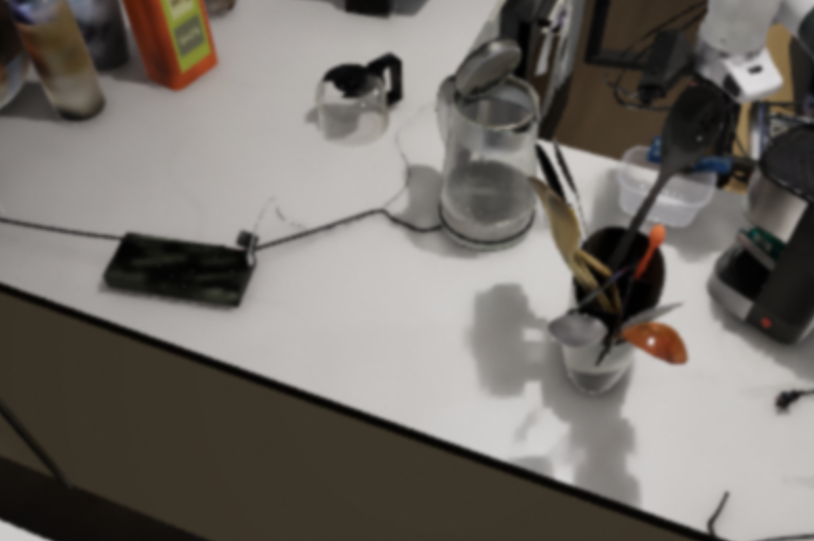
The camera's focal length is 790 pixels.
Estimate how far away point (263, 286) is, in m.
1.22
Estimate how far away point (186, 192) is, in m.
1.33
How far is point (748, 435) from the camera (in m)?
1.09
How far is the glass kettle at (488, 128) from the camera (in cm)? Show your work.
Real size ≈ 29.9 cm
Edge pixels: (488, 41), (488, 240)
Size in pixels = 240 − 41 = 199 px
Depth = focal length × real size ÷ size in pixels = 790 × 29.9 ÷ 199 = 118.7 cm
